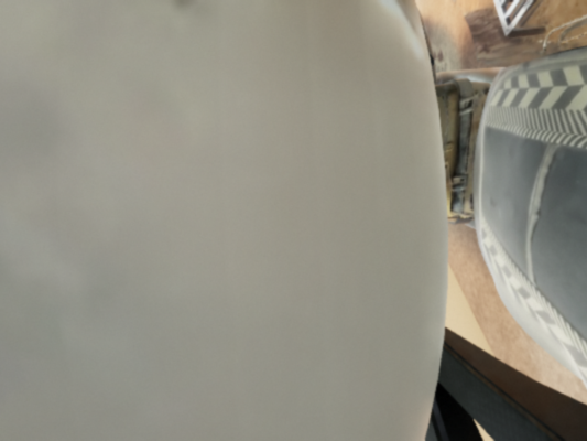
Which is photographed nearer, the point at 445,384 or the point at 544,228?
the point at 445,384

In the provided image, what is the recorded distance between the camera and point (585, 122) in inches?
8.50

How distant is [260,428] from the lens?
0.036 meters

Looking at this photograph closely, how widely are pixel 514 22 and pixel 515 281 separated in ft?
5.342

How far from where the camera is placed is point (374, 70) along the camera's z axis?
0.041m

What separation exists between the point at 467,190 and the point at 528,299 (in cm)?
22.7

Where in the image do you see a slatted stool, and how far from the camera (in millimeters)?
(509, 29), 1499 millimeters

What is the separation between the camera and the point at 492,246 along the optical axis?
363 mm

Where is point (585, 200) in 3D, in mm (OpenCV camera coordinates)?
(178, -12, 220)

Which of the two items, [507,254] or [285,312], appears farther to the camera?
[507,254]

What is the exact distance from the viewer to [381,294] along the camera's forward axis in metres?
0.038

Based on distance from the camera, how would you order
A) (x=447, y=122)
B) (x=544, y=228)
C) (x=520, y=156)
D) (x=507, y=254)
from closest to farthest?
1. (x=544, y=228)
2. (x=520, y=156)
3. (x=507, y=254)
4. (x=447, y=122)

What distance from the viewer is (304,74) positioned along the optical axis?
0.036 metres

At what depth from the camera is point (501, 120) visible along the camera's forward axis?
33.1cm

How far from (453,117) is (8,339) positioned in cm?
52.7

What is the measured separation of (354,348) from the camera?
37mm

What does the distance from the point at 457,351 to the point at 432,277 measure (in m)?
0.041

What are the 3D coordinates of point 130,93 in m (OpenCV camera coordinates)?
(-0.015, -0.012, 0.034)
